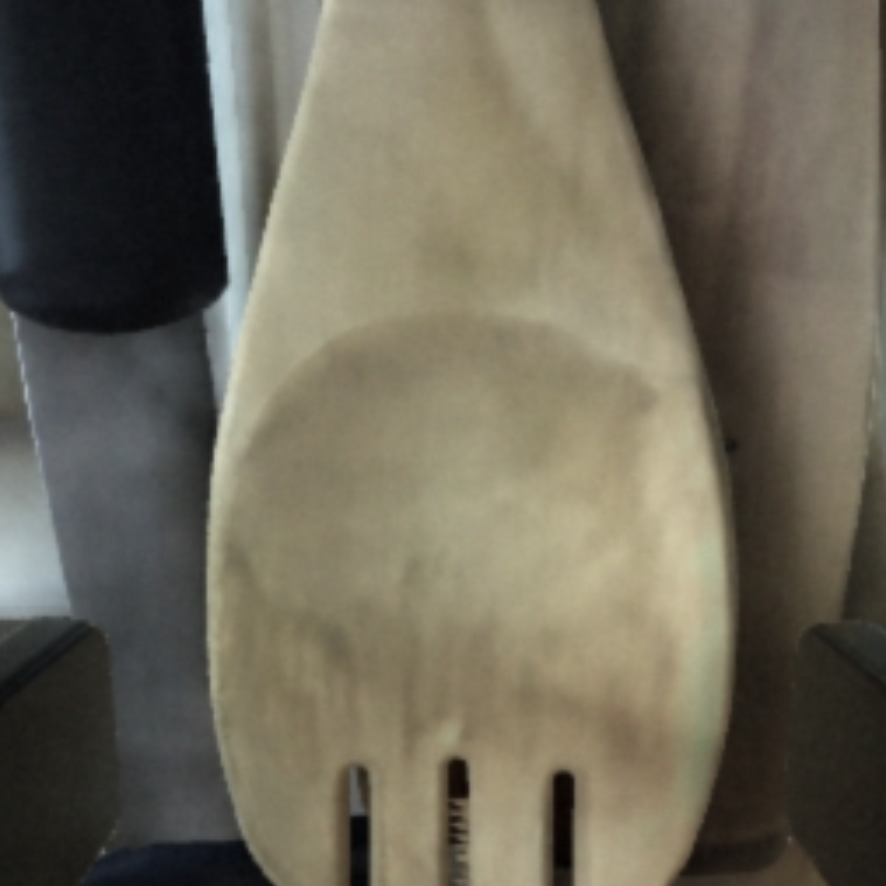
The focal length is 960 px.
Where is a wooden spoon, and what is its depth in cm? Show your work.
Location: (457, 502)
Edges: (213, 453), (724, 453)
Size in pixels = 724 - 213 = 511 px
True size: about 5.3 cm
Distance from the camera = focal length * true size / size in pixels = 960 * 5.3 / 511 = 10.0 cm
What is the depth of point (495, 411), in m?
0.10
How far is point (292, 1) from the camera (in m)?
0.10
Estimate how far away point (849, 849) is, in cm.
8.1
